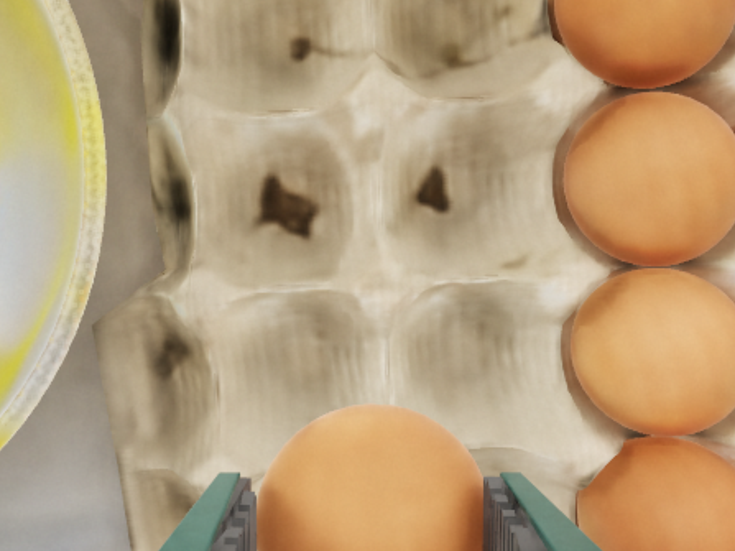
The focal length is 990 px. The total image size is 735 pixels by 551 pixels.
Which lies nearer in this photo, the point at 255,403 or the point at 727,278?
the point at 727,278

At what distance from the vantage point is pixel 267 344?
0.975ft

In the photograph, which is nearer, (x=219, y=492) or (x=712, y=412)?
(x=219, y=492)

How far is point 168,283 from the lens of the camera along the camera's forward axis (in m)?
0.277

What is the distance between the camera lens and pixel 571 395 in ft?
0.912

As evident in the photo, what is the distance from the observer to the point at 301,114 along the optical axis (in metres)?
0.271

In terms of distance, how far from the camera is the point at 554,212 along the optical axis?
0.275m

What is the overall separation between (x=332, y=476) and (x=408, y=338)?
0.393 ft

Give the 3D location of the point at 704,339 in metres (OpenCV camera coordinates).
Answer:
(0.085, 0.016, 0.253)

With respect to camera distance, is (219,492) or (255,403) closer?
(219,492)

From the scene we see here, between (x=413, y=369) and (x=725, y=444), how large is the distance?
0.089 m

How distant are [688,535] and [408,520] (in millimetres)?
112

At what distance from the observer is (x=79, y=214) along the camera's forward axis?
23.5cm

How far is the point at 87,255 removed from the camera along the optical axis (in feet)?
0.733

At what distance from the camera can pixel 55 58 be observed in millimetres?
241

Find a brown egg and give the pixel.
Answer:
(673, 380)

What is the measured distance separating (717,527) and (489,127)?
12.4 cm

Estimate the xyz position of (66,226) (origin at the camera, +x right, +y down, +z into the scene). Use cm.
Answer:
(-7.7, -1.3, 25.4)
